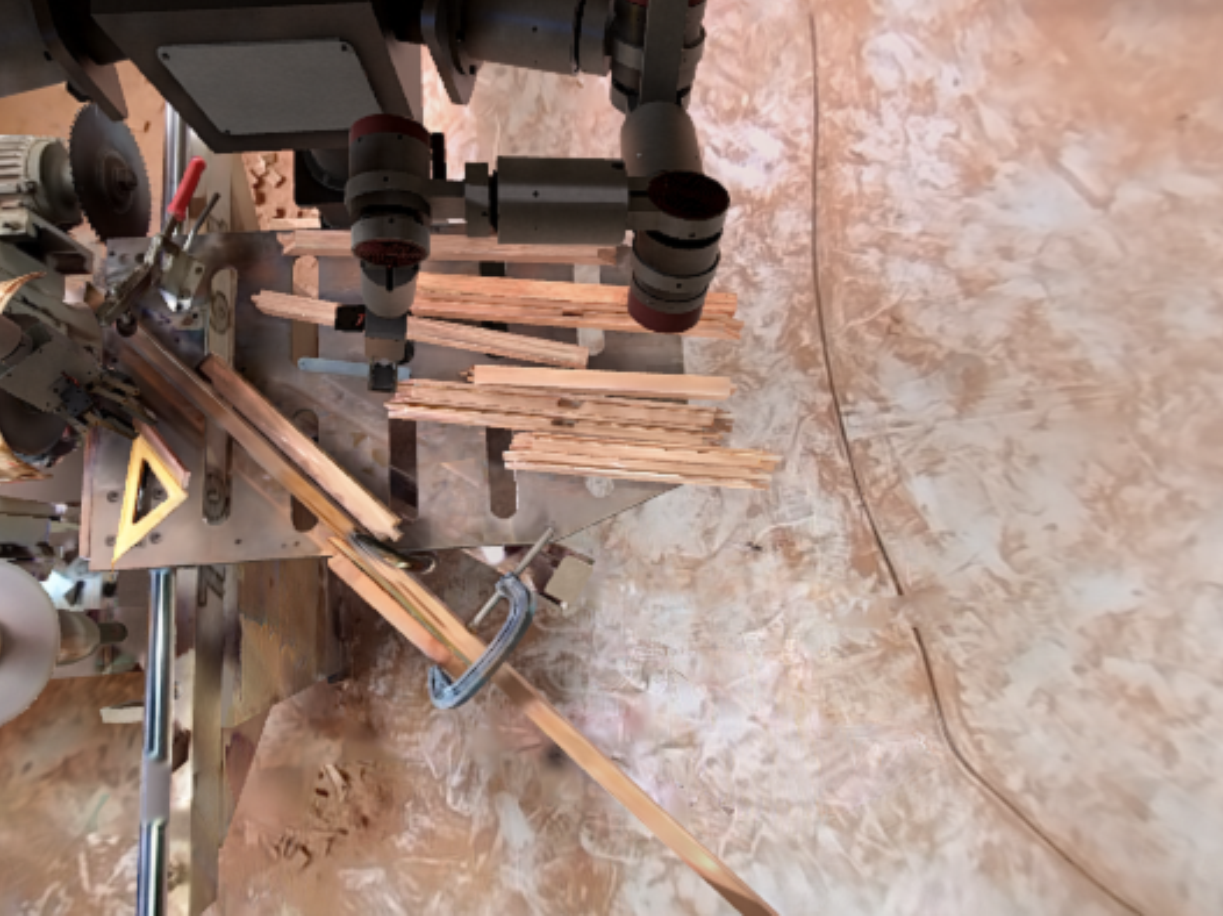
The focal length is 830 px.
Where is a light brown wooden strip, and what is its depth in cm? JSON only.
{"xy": [252, 410], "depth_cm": 123.5}
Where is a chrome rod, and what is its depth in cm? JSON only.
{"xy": [154, 828], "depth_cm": 122.4}
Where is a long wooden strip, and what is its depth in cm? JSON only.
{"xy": [415, 391], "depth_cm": 123.9}
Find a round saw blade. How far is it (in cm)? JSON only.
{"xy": [3, 635], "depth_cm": 116.5}
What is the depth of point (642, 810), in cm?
111.8
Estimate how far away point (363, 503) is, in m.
1.211
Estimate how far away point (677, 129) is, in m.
0.833
